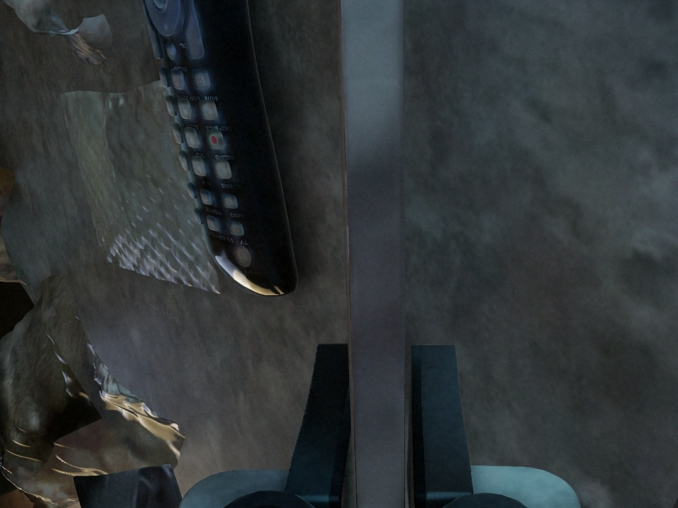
From this vantage point, how far off is the spot at <157, 375>?
Options: 429 mm | 301 mm | 149 mm | 212 mm
429 mm
need to line the fingers up with the black remote control at <236, 233>, which way, left or right?
Options: left | right
left
Identify whether the spot at <602, 376> is left or right of the gripper in the image.
Options: left | right
right
I need the distance from the fingertips to the spot at <608, 265>.
Options: 174 mm | 82 mm
82 mm
Need to know: does aligning with the spot at <157, 375> require a leftward move of the jaws?
Options: Yes | No
Yes
How far is the black remote control at <236, 233> beyond where the jaws currently end, along the gripper axis?
Options: 151 mm | 86 mm
151 mm
